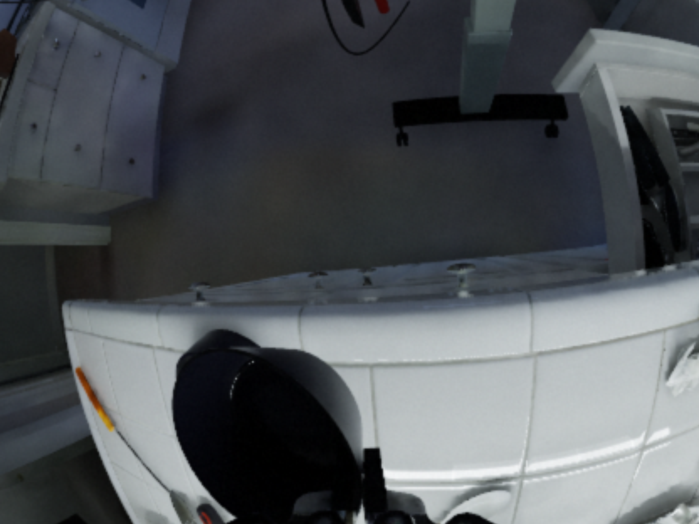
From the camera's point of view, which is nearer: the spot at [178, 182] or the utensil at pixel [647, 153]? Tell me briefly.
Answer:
I'd say the utensil at pixel [647, 153].
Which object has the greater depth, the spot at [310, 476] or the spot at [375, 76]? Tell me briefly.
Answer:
That would be the spot at [375, 76].
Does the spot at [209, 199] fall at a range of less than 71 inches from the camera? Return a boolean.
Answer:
true
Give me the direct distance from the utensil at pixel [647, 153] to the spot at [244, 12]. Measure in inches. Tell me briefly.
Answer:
Estimated: 73.3 inches.
